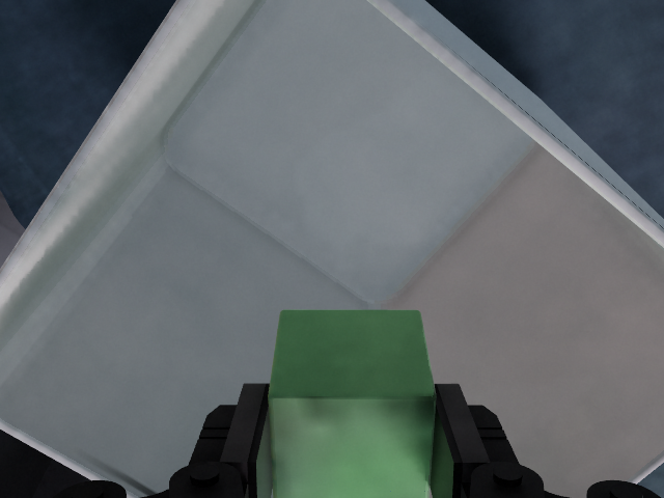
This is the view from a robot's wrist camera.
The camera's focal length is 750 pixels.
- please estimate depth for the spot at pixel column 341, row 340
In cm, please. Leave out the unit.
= 17.4
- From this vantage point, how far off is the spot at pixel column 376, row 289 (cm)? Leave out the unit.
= 32.4
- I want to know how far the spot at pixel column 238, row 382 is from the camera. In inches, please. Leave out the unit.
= 8.8
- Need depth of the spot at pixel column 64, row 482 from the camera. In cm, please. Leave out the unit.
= 52.2
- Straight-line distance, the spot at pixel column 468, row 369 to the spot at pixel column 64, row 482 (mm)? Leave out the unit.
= 380
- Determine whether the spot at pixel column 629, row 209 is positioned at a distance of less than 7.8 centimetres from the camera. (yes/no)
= no
